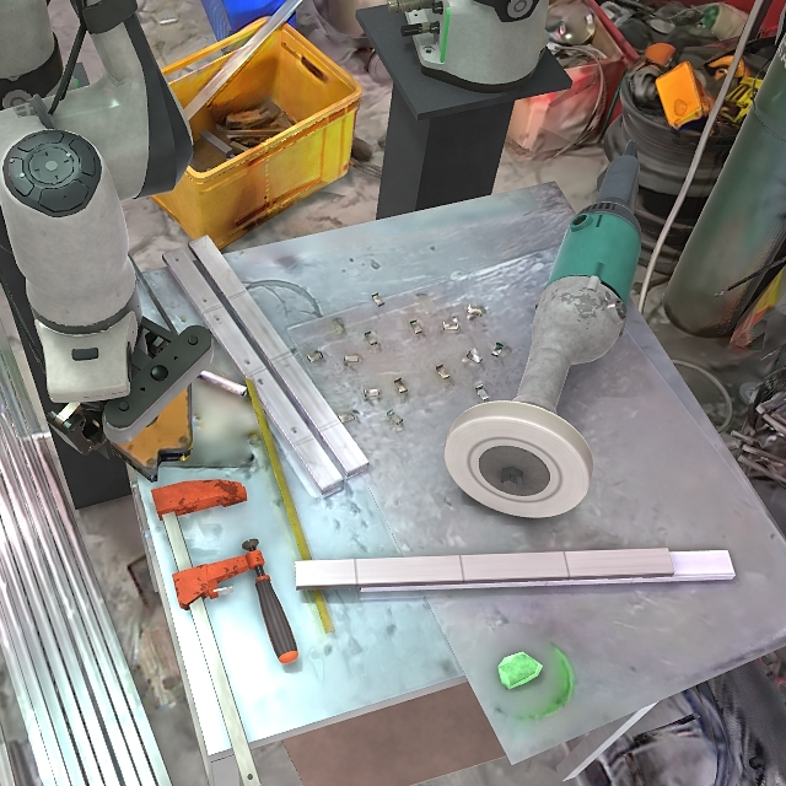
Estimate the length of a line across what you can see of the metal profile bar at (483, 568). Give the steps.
Real span ≈ 35.4 cm
Opposite edges: (295, 575), (671, 562)
Span in the image = √((671 - 295)² + (575 - 562)²) = 376 px
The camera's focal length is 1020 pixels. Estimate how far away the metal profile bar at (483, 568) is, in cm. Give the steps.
Depth = focal length · real span / span in the image = 1020 · 35.4 / 376 = 96.0 cm
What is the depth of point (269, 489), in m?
1.01
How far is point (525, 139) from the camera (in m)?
2.46
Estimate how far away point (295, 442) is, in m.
1.03
